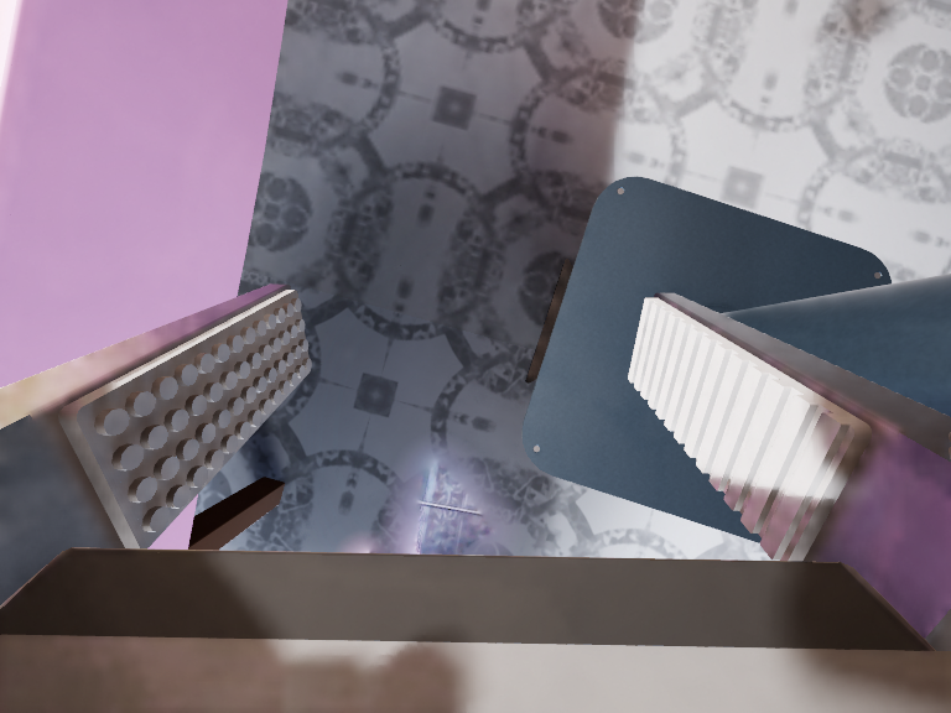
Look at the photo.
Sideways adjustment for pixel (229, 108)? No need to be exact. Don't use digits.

Left twenty-two centimetres.

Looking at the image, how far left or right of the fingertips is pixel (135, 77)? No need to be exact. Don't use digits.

Left twenty-two centimetres.

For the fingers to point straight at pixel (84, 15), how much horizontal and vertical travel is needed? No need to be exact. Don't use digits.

Left twenty-two centimetres; up twelve centimetres.

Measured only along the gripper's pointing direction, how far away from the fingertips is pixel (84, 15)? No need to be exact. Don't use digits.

Seventeen centimetres.

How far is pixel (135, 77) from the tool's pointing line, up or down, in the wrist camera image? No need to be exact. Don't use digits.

Up ten centimetres.

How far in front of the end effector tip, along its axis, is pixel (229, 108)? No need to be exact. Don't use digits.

Twenty-nine centimetres.

